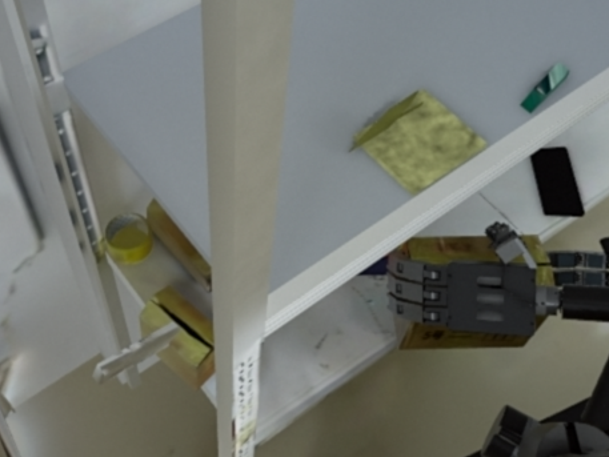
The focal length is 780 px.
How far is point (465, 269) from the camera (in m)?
1.141
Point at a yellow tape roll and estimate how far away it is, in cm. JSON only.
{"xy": [124, 233], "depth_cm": 155.3}
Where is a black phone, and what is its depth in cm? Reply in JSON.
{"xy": [549, 165], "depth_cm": 162.4}
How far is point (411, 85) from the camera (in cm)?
111.8
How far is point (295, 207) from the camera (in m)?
1.005
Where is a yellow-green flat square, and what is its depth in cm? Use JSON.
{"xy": [421, 156], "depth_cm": 104.2}
